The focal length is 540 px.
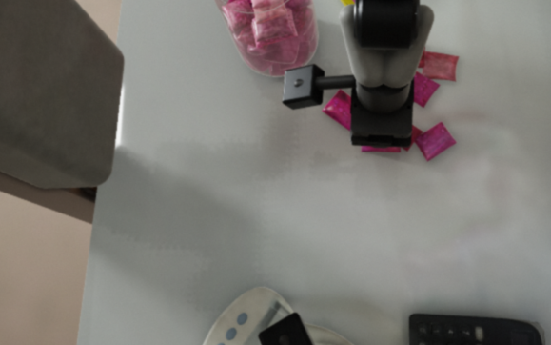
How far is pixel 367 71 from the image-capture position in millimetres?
510

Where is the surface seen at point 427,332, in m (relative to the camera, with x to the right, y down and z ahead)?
(0.184, 0.192, 0.644)

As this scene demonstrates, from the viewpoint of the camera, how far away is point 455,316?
641mm

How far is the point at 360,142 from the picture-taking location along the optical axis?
58.8 centimetres

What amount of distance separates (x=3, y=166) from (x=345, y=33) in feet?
1.12

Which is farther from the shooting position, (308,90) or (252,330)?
(252,330)

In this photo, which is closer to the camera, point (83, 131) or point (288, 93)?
point (83, 131)

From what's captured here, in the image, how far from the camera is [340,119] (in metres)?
0.73

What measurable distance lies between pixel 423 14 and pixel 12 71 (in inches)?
13.59

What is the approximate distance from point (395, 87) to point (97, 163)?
31.1cm

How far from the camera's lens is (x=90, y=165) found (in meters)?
0.55

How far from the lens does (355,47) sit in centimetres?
50.0

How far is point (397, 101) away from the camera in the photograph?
0.54 m

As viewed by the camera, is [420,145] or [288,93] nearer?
[288,93]

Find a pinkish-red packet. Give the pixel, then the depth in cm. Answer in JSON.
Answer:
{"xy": [444, 64], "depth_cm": 72.8}

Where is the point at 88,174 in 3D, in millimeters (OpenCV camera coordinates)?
(-189, 2, 558)

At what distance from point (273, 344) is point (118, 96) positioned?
1.048ft

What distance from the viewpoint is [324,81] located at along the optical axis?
56.9cm

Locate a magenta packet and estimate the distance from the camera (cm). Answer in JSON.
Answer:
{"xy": [427, 139], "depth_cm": 70.4}
